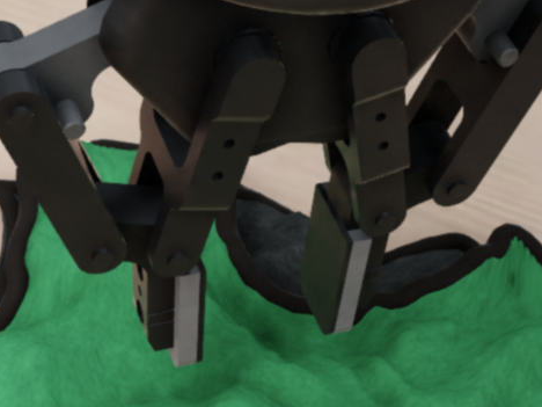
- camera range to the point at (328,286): 13.7 in
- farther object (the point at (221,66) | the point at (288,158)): The point at (288,158)
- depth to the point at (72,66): 10.7 in
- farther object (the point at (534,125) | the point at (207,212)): The point at (534,125)
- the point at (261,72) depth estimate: 10.6 in
